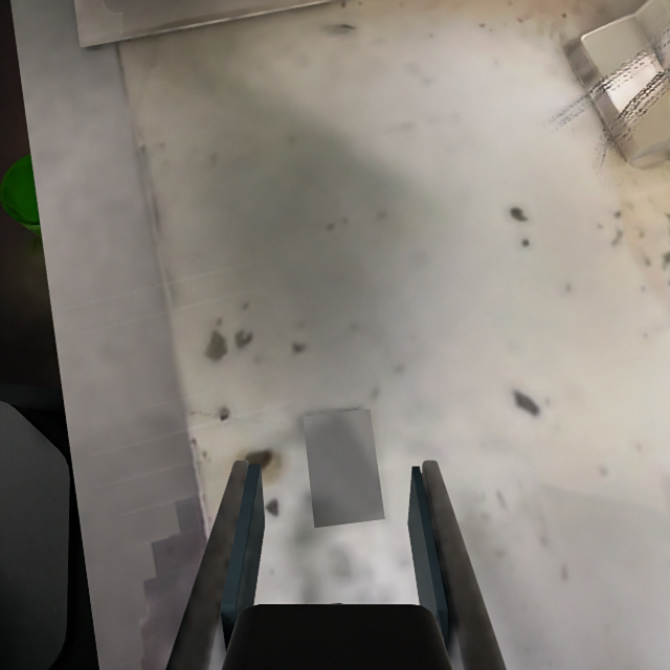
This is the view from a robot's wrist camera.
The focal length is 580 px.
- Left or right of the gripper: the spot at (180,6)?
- left
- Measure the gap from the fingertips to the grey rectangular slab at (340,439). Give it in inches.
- approximately 1.0 in
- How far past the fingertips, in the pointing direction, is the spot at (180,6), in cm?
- approximately 14.1 cm
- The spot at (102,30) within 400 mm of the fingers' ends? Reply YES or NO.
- YES
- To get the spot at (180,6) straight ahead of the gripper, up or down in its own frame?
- up
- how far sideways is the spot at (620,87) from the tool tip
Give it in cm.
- right: 10.1 cm
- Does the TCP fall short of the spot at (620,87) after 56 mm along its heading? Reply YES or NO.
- YES
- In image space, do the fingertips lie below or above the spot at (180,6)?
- below
